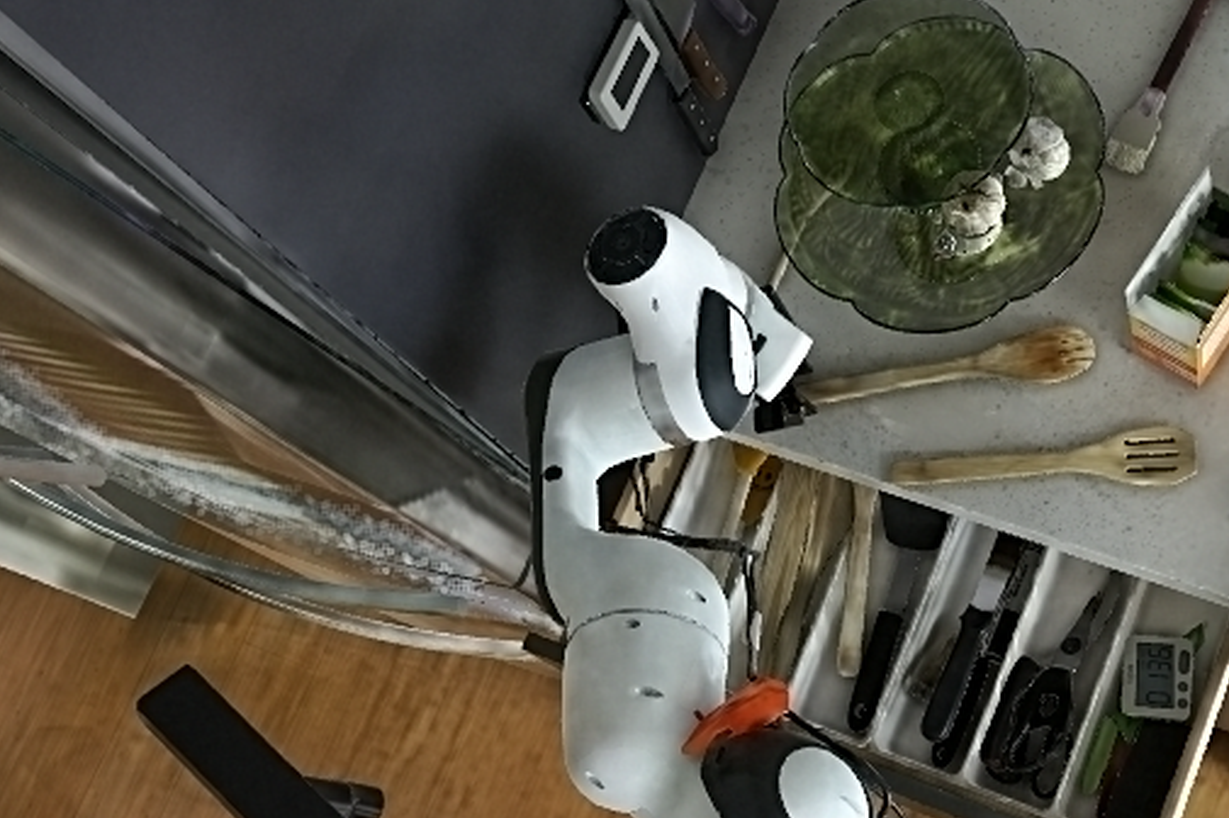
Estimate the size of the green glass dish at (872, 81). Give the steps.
Actual size ≈ 21.1 cm
Edges: (831, 192), (987, 2)
Apparent size = √((987 − 831)² + (192 − 2)²) = 246 px
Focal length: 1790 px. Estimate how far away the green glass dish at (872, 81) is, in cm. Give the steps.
Depth = focal length × actual size ÷ apparent size = 1790 × 21.1 ÷ 246 = 153.5 cm
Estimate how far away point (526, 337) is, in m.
1.564
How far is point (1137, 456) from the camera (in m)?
1.623
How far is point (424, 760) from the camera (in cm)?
263.5
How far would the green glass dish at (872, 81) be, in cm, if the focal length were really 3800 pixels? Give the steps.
Depth = focal length × actual size ÷ apparent size = 3800 × 21.1 ÷ 246 = 325.9 cm
